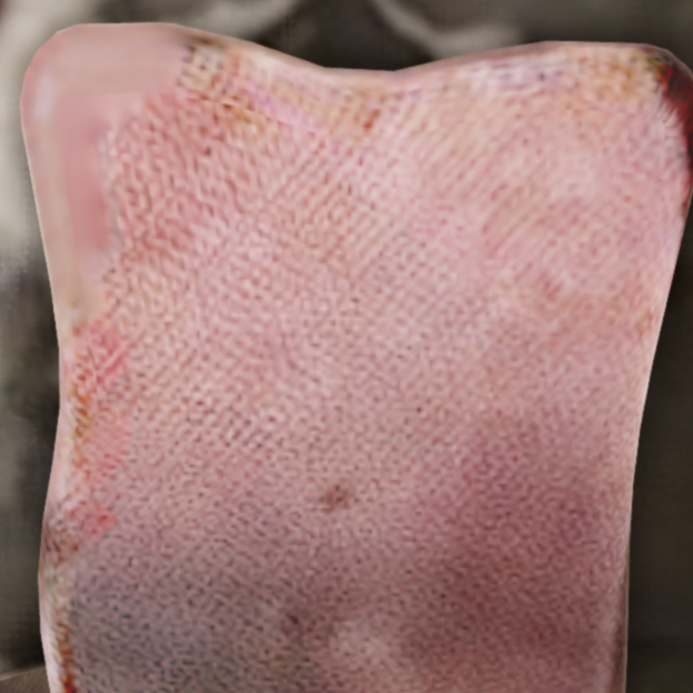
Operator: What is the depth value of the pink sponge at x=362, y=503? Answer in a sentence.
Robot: Judging by eye, the pink sponge at x=362, y=503 is 0.104 m from the camera.
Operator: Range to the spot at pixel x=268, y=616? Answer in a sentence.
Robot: Seen from the camera, the spot at pixel x=268, y=616 lies at a depth of 0.109 m.
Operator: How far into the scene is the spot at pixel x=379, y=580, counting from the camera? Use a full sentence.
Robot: The distance between the camera and the spot at pixel x=379, y=580 comes out to 0.107 m.
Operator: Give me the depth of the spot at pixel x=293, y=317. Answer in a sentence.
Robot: The image puts the spot at pixel x=293, y=317 at a depth of 0.097 m.
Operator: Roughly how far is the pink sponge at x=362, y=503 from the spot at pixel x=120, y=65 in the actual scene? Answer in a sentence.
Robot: The pink sponge at x=362, y=503 and the spot at pixel x=120, y=65 sit about 0.052 m from each other.
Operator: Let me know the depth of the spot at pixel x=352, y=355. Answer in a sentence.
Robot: From the lens, the spot at pixel x=352, y=355 is about 0.099 m away.
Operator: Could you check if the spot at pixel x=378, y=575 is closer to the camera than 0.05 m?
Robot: nope
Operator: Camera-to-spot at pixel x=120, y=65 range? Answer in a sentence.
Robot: From the lens, the spot at pixel x=120, y=65 is about 0.090 m away.
